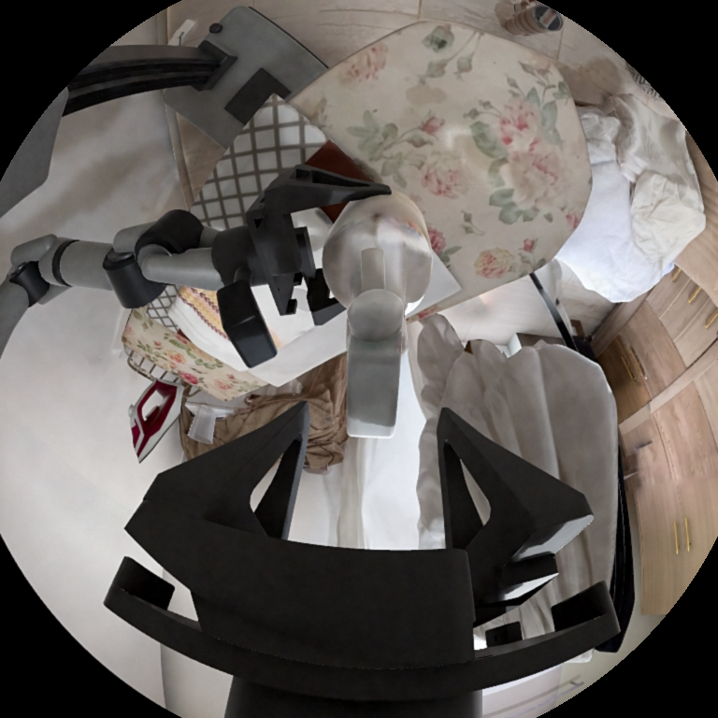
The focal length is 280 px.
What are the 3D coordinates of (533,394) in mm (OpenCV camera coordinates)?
(234, 47, 317)

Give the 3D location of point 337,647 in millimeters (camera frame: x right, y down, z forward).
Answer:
(-3, 43, 25)

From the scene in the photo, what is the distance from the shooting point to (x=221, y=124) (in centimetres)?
63.8

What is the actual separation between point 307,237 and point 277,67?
0.879 metres

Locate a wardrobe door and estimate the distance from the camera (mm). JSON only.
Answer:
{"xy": [656, 444], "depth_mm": 892}

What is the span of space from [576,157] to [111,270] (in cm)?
50.5

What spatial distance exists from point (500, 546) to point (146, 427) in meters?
0.823

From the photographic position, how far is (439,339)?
54.7 cm

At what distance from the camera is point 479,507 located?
0.341 metres

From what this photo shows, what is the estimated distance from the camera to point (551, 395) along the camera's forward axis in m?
0.303

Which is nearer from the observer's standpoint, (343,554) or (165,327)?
(343,554)

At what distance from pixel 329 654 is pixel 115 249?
1.010 ft

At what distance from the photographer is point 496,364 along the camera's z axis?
1.253 feet

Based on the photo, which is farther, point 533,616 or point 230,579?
point 533,616

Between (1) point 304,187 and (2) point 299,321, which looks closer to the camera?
(1) point 304,187

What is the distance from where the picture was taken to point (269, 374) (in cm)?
58.9

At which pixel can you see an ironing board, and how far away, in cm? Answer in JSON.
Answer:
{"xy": [504, 199], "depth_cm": 25.7}

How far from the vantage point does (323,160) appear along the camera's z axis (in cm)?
23.5

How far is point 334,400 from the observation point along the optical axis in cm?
103.1
